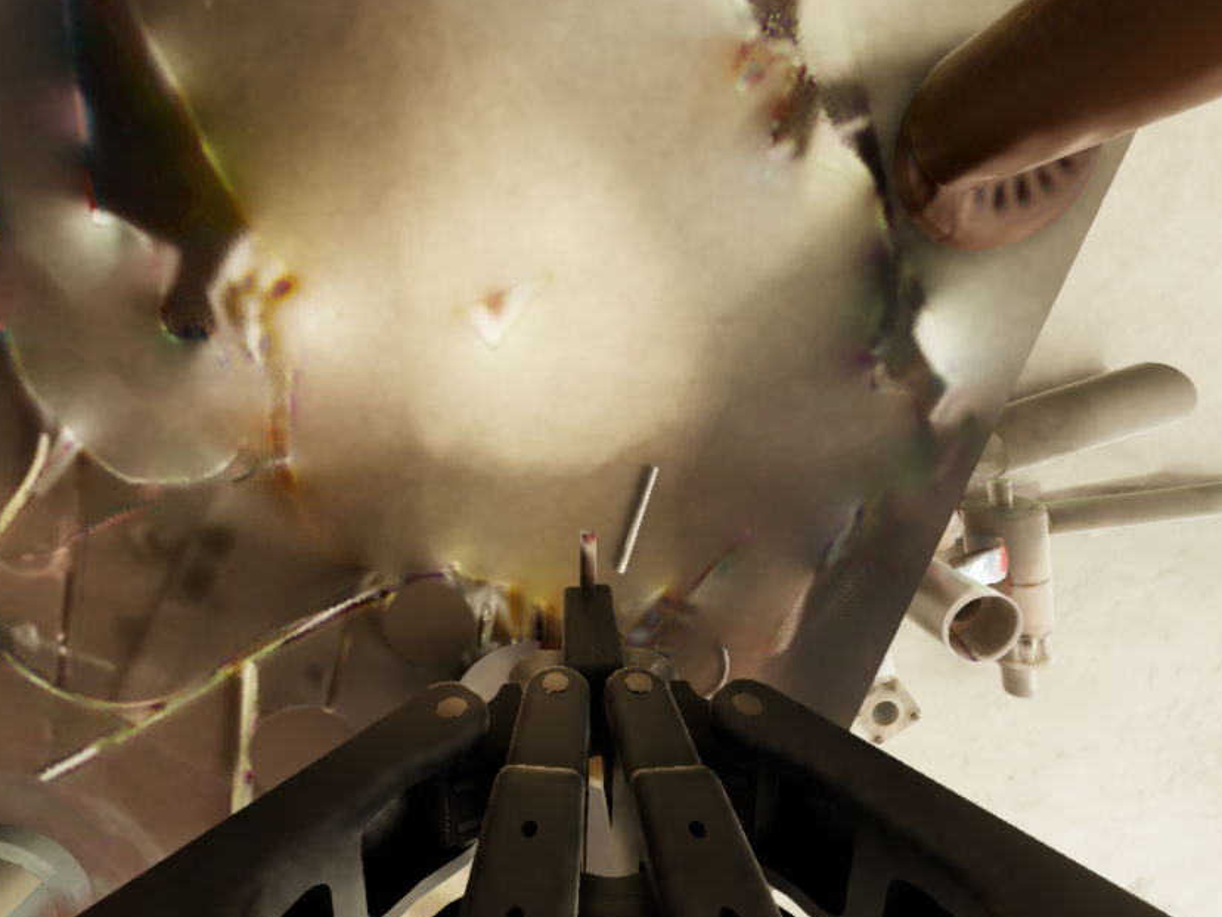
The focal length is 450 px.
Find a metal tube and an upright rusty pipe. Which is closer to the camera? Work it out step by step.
Metal tube: at (971, 631), depth ≈ 86.1 cm
Upright rusty pipe: at (1045, 62), depth ≈ 13.7 cm
Depths: 13.7 < 86.1
Closer: upright rusty pipe
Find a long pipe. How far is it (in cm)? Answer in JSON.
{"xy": [1219, 496], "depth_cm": 92.4}
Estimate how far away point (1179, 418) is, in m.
0.837
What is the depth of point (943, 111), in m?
0.171
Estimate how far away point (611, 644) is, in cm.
9.9
